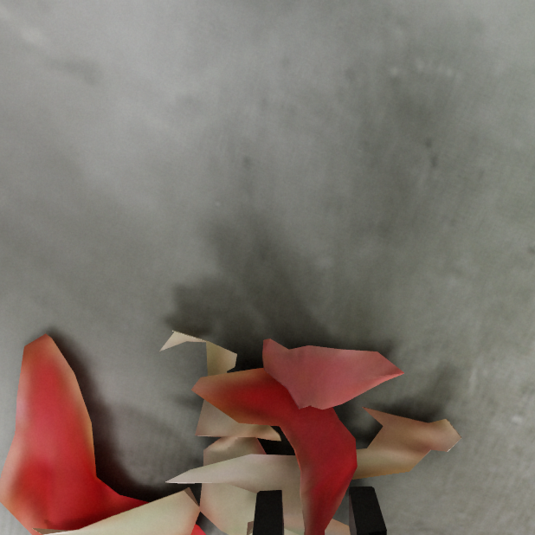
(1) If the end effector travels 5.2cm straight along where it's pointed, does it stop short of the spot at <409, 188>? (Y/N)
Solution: N.
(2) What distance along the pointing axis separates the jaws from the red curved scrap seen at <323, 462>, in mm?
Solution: Approximately 5mm.
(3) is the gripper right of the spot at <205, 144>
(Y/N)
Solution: Y.
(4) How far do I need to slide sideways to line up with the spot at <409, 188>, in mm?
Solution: Right 26mm.
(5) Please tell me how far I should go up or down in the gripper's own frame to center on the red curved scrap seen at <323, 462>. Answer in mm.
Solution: Up 13mm.
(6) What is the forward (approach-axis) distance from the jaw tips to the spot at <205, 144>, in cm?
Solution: Approximately 2.3cm.
